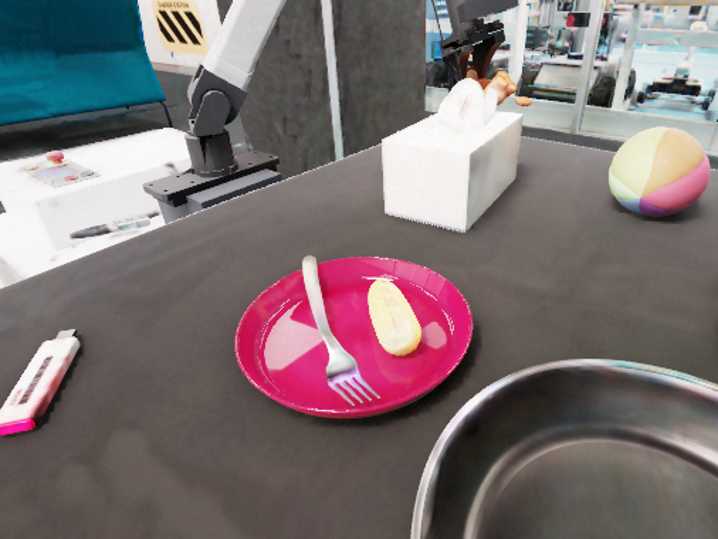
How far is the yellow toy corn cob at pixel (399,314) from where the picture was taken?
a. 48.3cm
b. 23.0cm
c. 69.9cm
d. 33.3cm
d.

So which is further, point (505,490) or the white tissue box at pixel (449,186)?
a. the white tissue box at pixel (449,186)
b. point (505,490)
a.

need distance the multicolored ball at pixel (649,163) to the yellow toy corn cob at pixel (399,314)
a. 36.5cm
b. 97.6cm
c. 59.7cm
a.

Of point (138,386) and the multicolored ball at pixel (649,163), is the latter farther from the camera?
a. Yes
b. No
a.

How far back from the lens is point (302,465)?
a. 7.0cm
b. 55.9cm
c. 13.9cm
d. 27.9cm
d.

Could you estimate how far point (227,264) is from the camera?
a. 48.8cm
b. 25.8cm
a.

